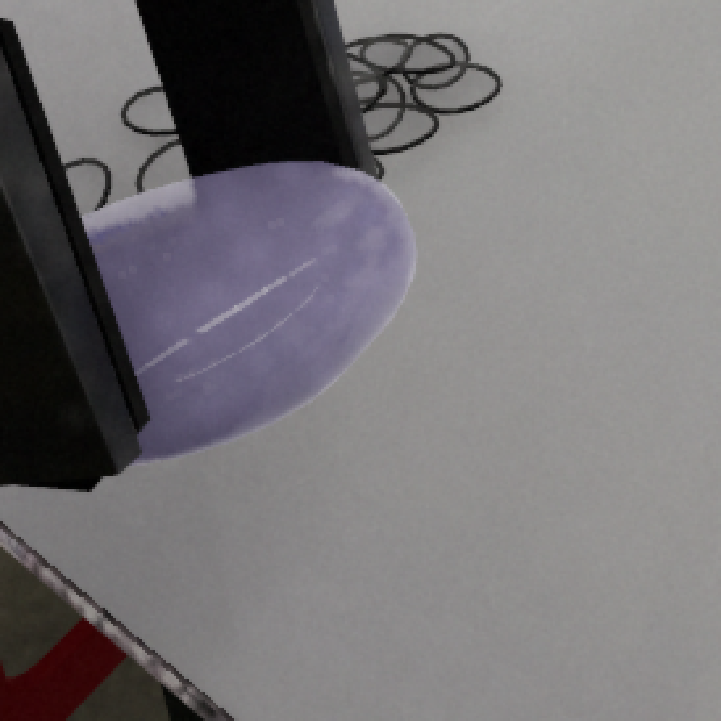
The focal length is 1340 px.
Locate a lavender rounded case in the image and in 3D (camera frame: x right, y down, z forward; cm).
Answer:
(214, 261), at (-1.4, -1.0, 13.1)

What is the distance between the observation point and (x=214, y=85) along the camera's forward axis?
0.566ft

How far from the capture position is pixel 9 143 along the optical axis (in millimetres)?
112

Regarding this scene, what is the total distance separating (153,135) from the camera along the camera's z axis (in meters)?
0.282

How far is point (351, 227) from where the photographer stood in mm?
142

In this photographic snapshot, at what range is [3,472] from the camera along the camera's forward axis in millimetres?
127

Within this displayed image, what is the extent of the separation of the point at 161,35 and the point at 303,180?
0.127 feet

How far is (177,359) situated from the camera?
0.415ft

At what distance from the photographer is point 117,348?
0.123 m

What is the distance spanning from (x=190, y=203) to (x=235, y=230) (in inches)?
0.52

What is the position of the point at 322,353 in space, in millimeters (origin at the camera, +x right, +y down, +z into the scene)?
(-4, -1, 133)

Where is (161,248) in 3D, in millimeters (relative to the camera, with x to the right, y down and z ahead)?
(-20, -11, 134)

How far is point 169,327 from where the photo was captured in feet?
0.416
